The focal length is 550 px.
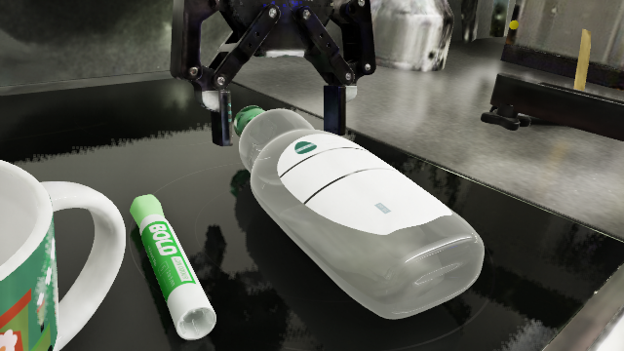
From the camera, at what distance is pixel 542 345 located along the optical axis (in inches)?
10.97

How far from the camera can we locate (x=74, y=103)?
0.534m

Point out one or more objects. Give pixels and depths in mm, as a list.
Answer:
- green marker (174, 267): 271 mm
- clear bottle (300, 173): 331 mm

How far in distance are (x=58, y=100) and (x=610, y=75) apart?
0.851m

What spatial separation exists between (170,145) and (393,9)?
49.7 centimetres

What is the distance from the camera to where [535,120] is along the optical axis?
0.639 meters

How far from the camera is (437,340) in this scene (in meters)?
0.272

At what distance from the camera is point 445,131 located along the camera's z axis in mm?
589

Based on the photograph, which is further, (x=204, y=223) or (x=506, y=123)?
(x=506, y=123)

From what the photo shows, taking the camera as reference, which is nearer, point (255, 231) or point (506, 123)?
point (255, 231)

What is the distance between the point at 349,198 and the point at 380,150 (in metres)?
0.222

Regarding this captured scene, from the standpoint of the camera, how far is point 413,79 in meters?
0.806

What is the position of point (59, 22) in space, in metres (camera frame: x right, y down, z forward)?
(-0.272, -0.165, 0.591)

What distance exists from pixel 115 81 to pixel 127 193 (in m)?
0.311

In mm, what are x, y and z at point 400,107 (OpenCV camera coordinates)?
(105, -81, 654)

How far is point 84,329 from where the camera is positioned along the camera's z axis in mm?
250

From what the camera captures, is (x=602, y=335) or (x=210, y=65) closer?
(x=602, y=335)

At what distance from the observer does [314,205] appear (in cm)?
30.6
